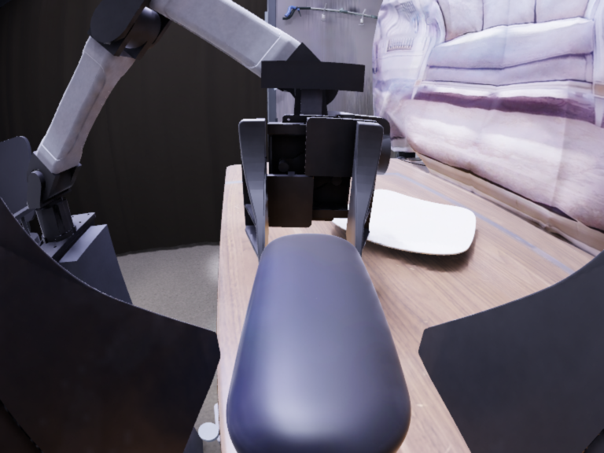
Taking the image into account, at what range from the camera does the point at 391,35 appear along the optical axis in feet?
2.92

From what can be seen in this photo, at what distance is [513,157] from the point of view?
1.495 feet

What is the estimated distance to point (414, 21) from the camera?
2.534ft

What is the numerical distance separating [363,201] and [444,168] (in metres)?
0.61

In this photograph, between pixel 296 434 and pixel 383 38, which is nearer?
pixel 296 434

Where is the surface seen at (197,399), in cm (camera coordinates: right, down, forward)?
(-3.0, 5.0, 7.0)

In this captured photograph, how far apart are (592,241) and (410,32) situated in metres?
0.86

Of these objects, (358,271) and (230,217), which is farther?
(230,217)

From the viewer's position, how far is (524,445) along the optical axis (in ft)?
0.11

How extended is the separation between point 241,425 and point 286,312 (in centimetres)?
5.3

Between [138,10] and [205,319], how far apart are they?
1474 millimetres

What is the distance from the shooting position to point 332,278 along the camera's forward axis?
0.470ft

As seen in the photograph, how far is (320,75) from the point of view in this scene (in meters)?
0.23

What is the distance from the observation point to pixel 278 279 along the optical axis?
5.62 inches

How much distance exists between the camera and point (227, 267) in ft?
1.10

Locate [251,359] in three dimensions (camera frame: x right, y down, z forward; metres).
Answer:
(-0.018, 0.048, 0.096)

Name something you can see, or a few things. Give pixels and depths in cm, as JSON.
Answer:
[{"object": "glasses case", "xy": [325, 362], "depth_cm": 9.3}, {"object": "white plate", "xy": [451, 226], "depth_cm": 41.6}]

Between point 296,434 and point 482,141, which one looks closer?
point 296,434
